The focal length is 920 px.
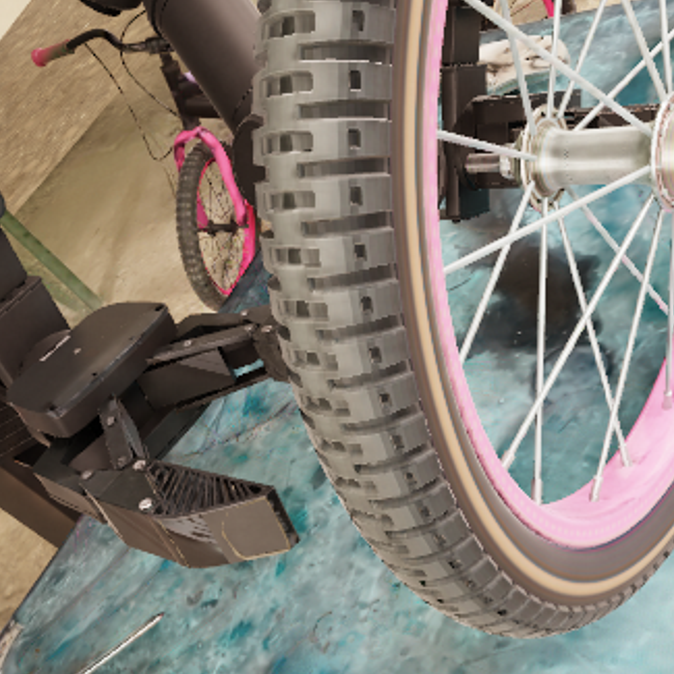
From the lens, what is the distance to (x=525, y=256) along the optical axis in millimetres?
697

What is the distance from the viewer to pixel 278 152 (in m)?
0.241

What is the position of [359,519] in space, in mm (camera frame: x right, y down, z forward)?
(7, 57, 282)

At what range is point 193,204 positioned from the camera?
203.1 cm

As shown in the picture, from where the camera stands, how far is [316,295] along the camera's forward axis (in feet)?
0.796

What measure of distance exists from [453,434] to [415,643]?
28.8 centimetres

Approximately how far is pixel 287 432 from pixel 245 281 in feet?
0.722

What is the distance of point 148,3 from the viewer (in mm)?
788

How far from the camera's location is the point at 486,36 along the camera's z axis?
923 mm

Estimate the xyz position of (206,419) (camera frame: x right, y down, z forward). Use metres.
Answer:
(-0.111, 0.071, 0.772)

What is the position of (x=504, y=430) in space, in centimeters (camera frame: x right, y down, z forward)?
(10.8, 6.1, 59.6)

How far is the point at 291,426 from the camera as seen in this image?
71.0 cm

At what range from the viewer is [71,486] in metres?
0.347

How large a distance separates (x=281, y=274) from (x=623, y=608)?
1.038 feet

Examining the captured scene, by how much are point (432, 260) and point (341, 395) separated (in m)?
0.048

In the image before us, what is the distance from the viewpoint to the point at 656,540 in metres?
0.419

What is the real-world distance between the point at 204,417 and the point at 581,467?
346 mm

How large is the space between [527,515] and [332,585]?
278 mm
